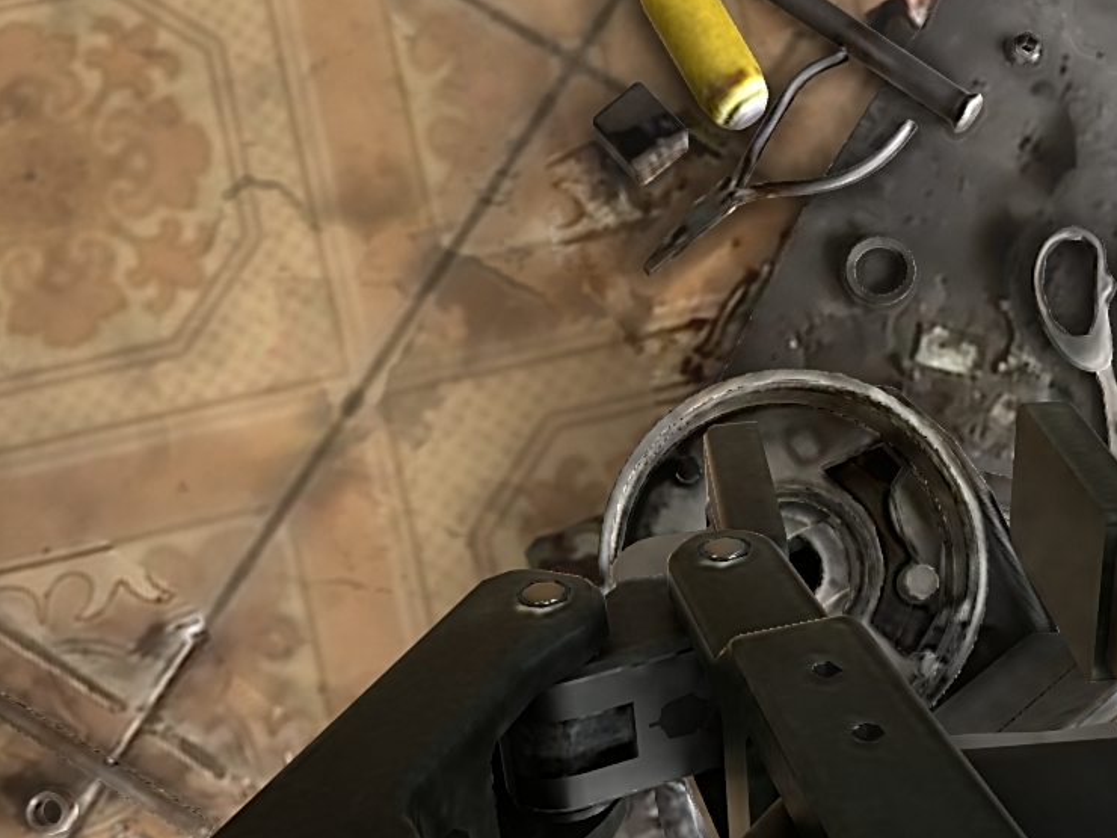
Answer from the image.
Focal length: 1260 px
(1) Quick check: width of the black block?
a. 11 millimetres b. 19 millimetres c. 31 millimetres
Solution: c
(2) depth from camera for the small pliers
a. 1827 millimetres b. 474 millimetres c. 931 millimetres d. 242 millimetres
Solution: b
